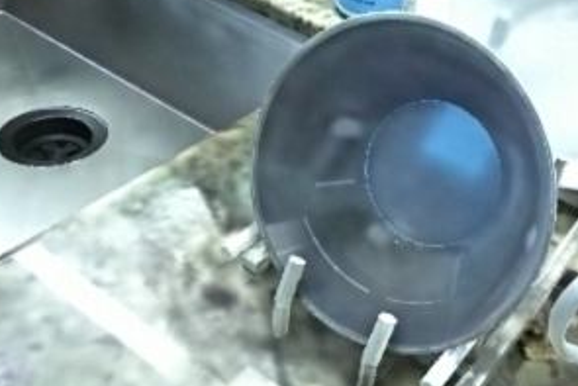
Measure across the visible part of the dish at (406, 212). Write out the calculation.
Real size ~ 14.5 cm
Edges: (402, 12), (402, 354)
Apparent size = 354 - 12 = 342 px
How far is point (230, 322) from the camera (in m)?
0.346
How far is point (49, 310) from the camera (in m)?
0.337
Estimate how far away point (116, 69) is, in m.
0.769
